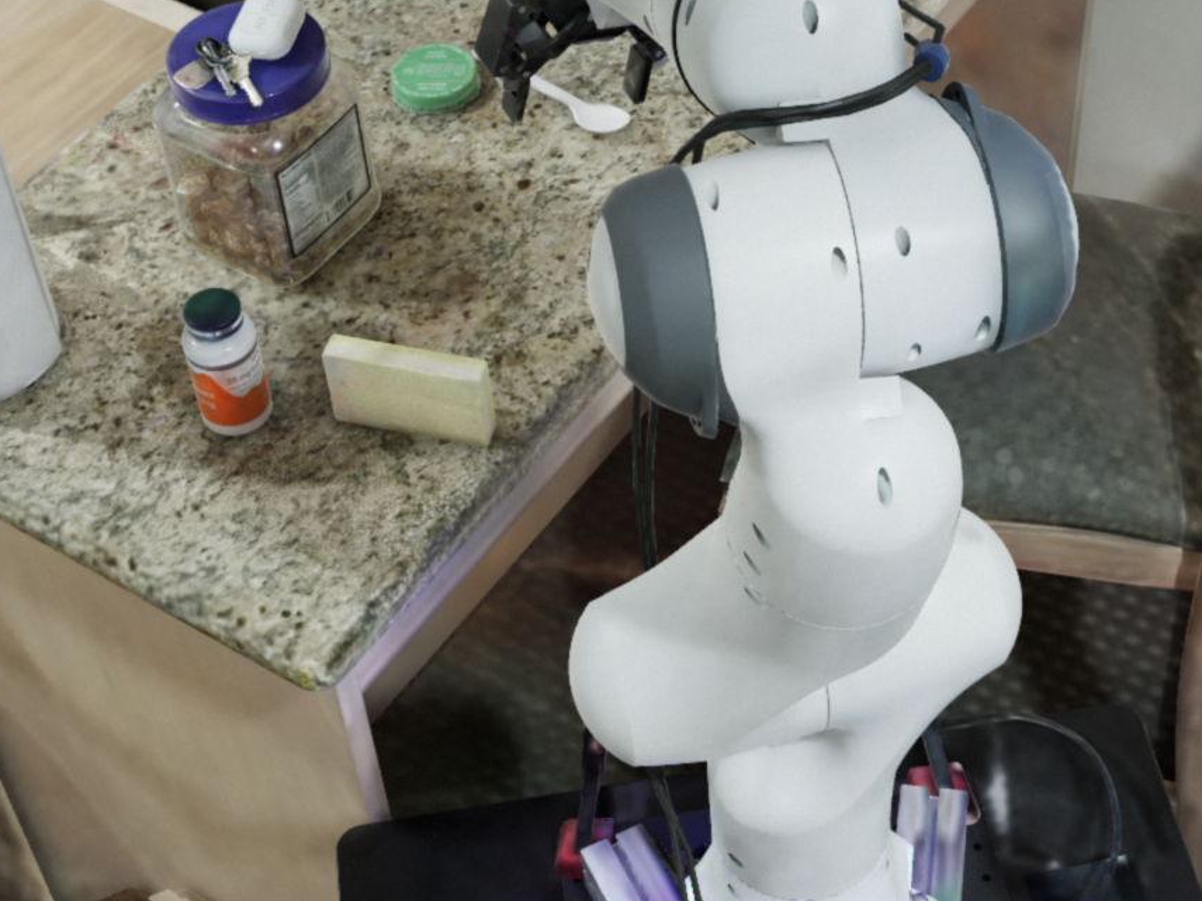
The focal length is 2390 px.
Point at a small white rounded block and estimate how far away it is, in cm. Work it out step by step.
Pixel: (280, 16)
Edges: (239, 12), (294, 40)
Apparent size = sqrt((294 - 239)^2 + (40 - 12)^2) = 62 px
Physical size: about 4.6 cm
Depth = focal length * physical size / apparent size = 2390 * 4.6 / 62 = 177.3 cm
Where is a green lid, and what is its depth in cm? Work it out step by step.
Pixel: (422, 75)
Edges: (390, 79), (480, 79)
Apparent size = 480 - 390 = 90 px
Physical size: about 7.2 cm
Depth = focal length * physical size / apparent size = 2390 * 7.2 / 90 = 191.2 cm
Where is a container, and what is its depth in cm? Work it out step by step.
Pixel: (287, 201)
Edges: (172, 197), (372, 157)
Apparent size = sqrt((372 - 172)^2 + (197 - 157)^2) = 204 px
Physical size: about 15.0 cm
Depth = focal length * physical size / apparent size = 2390 * 15.0 / 204 = 175.7 cm
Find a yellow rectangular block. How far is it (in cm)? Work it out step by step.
Pixel: (453, 387)
Edges: (326, 376), (493, 404)
Apparent size = sqrt((493 - 326)^2 + (404 - 376)^2) = 169 px
Physical size: about 11.8 cm
Depth = focal length * physical size / apparent size = 2390 * 11.8 / 169 = 166.9 cm
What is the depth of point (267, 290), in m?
1.778
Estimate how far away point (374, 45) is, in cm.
197.1
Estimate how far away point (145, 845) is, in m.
2.050
